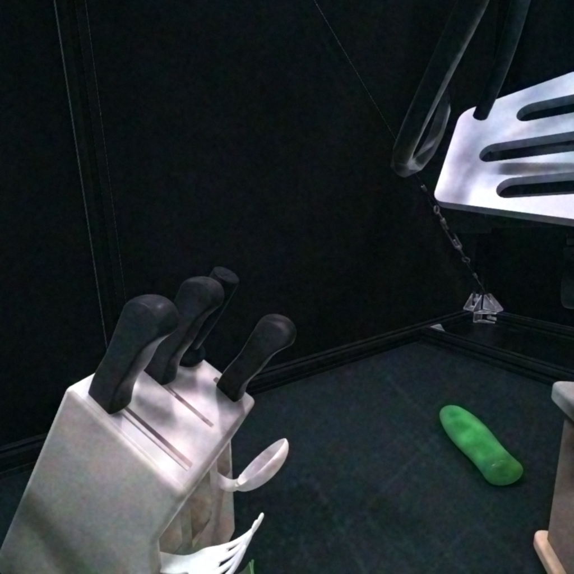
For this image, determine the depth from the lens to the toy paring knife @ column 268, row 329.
It's 165 millimetres away.

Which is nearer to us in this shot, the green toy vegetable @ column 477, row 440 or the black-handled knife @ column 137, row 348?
The black-handled knife is nearer the lens.

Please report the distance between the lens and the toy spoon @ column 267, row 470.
Depth: 178 millimetres.

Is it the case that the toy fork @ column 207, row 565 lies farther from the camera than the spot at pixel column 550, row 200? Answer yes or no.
yes

